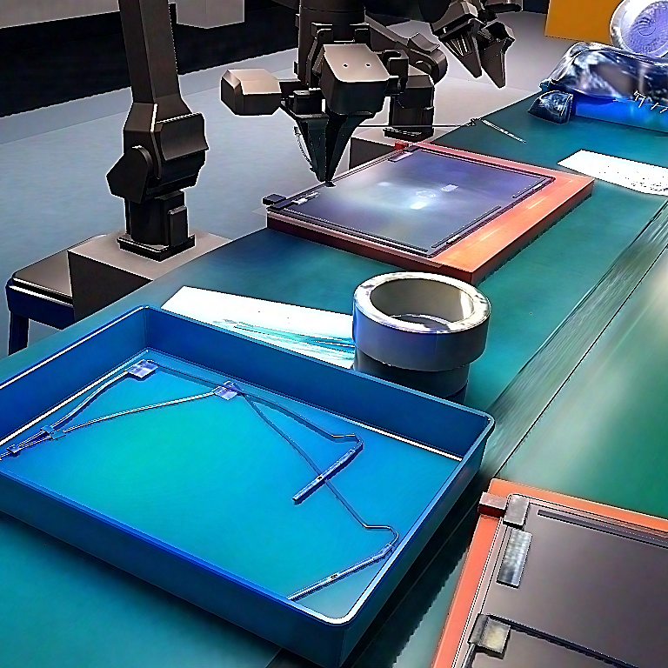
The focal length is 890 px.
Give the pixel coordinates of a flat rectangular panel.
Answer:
[409, 212]

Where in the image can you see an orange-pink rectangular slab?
(465,587)

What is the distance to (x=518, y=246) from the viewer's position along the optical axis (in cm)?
105.4

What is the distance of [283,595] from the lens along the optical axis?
545 millimetres

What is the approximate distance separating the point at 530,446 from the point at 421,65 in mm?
847

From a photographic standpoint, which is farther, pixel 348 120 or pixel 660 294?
pixel 660 294

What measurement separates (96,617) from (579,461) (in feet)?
1.240

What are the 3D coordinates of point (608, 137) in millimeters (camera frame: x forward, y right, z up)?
(1523, 470, 336)

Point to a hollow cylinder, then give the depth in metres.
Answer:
(375, 337), 0.694 metres

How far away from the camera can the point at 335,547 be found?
0.584 m

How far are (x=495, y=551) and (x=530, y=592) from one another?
0.038m

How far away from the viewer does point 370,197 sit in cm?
113.4

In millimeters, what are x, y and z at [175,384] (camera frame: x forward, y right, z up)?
(751, -134, -43)

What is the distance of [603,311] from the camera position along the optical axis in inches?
36.32

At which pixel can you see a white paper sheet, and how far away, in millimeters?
(653, 180), 1318 millimeters

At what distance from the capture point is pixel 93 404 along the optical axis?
28.33 inches

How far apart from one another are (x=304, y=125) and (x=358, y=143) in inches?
25.70

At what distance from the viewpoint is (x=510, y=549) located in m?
0.567

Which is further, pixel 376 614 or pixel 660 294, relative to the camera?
pixel 660 294

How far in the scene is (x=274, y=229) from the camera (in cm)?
107.8

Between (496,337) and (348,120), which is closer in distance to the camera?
(348,120)
